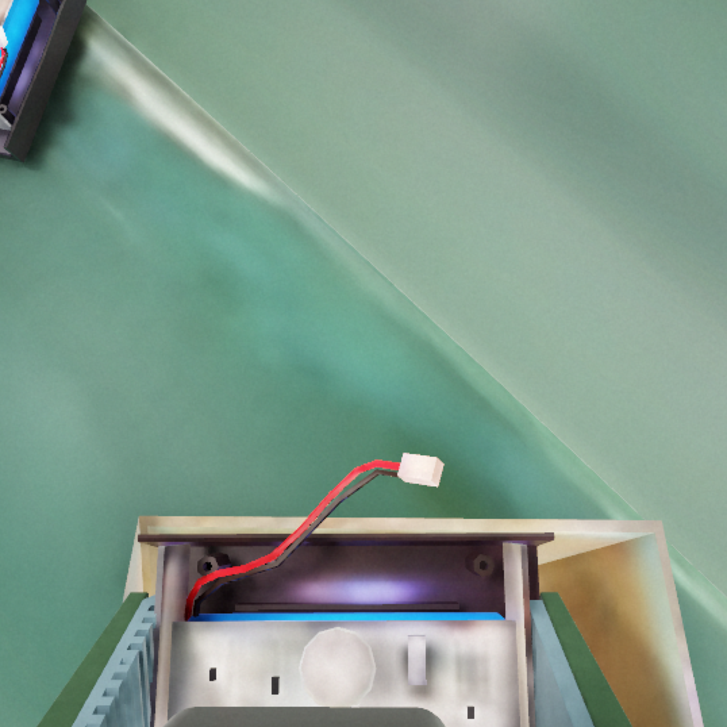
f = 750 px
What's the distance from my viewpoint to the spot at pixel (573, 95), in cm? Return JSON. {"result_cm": 36.2}
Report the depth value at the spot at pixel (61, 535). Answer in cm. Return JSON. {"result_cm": 29.5}
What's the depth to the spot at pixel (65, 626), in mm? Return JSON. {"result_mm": 287}
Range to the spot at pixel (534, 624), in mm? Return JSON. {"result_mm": 137}
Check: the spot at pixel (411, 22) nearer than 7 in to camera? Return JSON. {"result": false}
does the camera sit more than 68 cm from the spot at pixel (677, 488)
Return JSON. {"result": false}
